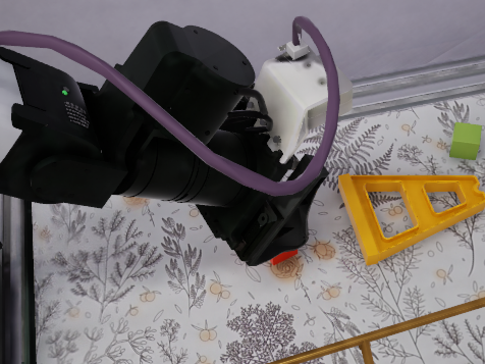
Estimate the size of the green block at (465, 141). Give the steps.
Real size ≈ 3.5 cm
Opposite edges: (463, 159), (468, 123)
Size in the image = √((468 - 463)² + (159 - 123)²) = 36 px
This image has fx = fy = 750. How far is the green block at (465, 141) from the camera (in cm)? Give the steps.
Depth = focal length · real size / size in the image = 750 · 3.5 / 36 = 72.9 cm
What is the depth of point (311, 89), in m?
0.516
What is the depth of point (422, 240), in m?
0.690
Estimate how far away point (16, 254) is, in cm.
71.8
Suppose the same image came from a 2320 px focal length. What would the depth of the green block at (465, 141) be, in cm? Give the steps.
Depth = focal length · real size / size in the image = 2320 · 3.5 / 36 = 225.6 cm
